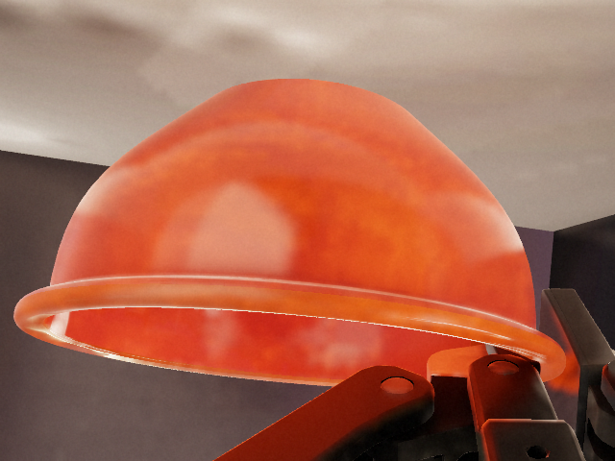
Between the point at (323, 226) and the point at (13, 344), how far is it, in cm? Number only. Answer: 25.1
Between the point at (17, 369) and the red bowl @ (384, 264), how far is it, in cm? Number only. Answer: 25.5
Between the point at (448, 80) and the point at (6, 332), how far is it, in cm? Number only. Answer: 23.6
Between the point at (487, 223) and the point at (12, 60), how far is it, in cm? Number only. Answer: 13.8
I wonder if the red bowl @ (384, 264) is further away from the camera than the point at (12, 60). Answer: No
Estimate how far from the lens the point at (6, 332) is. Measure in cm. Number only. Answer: 32.0
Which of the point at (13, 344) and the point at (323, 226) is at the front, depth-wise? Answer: point at (323, 226)
